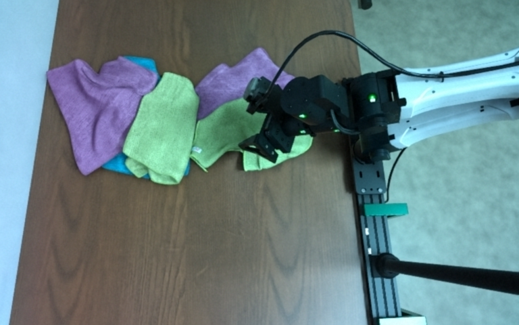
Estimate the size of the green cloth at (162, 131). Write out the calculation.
True size ≈ 25.7 cm
Endpoints: (149, 175), (179, 75)
Size in the image = √((179 - 149)² + (175 - 75)²) = 104 px
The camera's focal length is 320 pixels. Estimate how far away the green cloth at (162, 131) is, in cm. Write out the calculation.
Depth = focal length · true size / size in the image = 320 · 25.7 / 104 = 79.1 cm
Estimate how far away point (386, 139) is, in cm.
59.3
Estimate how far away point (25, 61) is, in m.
0.722
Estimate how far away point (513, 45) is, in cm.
178.0
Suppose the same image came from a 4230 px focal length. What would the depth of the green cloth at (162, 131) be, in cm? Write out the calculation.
Depth = focal length · true size / size in the image = 4230 · 25.7 / 104 = 1045.3 cm
